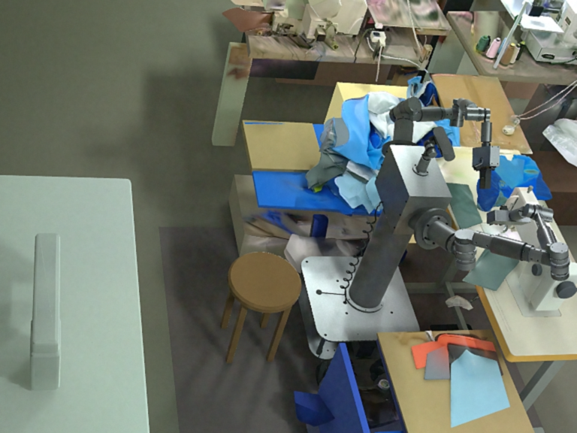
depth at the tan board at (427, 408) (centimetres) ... 317
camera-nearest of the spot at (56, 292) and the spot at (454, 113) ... spot at (56, 292)
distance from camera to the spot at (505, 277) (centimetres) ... 342
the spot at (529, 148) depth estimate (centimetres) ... 416
